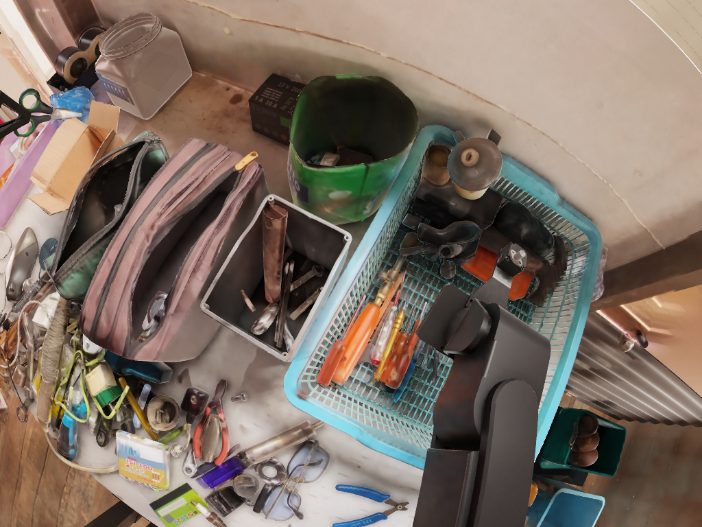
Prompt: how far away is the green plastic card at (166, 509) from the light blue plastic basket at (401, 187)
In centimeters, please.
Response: 56.7

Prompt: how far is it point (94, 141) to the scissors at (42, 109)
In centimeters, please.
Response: 16.0

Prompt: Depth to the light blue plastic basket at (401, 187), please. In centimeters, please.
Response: 38.4

